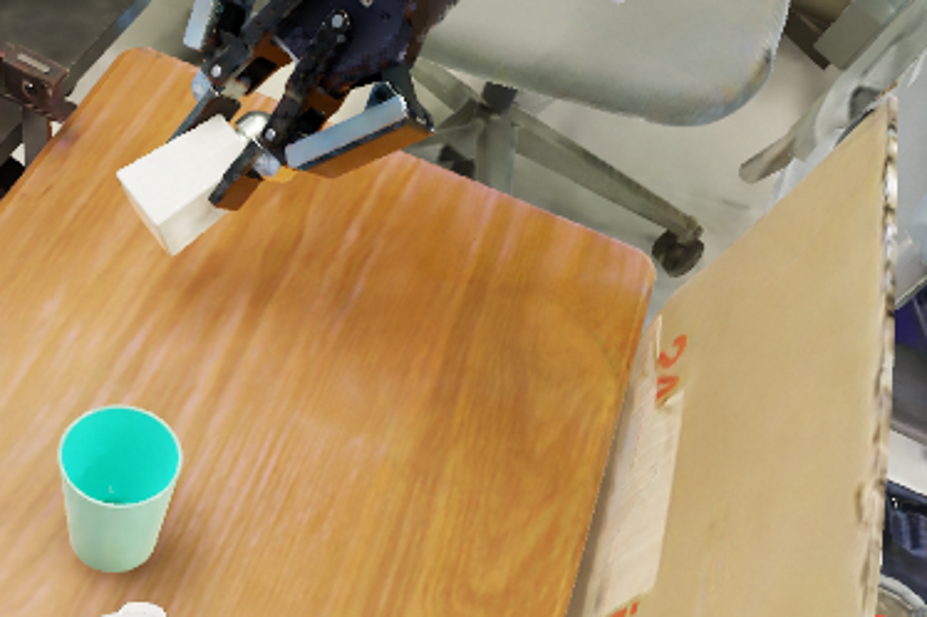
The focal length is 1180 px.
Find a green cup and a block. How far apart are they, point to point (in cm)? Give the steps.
Green cup: pixel (102, 452), depth ≈ 50.8 cm
Block: pixel (179, 219), depth ≈ 54.8 cm
Gap in the image plane ≈ 11.1 cm
Depth gap = 54.8 - 50.8 = 4.0 cm
Distance = sqrt(gap in the image plane^2 + depth gap^2) = sqrt(11.1^2 + 4.0^2) = 11.8 cm
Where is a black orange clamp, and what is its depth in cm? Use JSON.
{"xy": [40, 105], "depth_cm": 64.5}
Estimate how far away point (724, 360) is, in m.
0.591
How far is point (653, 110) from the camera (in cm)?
124.3
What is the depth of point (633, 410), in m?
0.673
